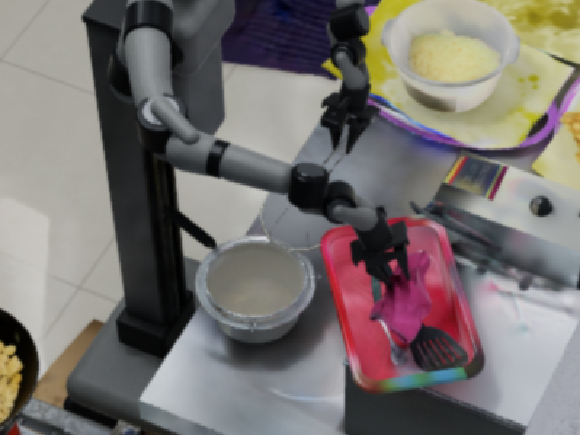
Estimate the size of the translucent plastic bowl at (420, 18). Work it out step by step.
Actual span ≈ 26.1 cm
Edges: (402, 82), (504, 16)
Span in pixels = √((504 − 402)² + (82 − 16)²) = 121 px
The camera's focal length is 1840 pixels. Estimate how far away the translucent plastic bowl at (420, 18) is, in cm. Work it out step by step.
Distance = focal length × actual span / span in pixels = 1840 × 26.1 / 121 = 396.9 cm
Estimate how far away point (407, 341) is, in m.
3.144
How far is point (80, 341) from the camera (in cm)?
456.1
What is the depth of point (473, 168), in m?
3.363
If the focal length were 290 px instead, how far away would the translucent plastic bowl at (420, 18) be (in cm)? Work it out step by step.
Distance = focal length × actual span / span in pixels = 290 × 26.1 / 121 = 62.6 cm
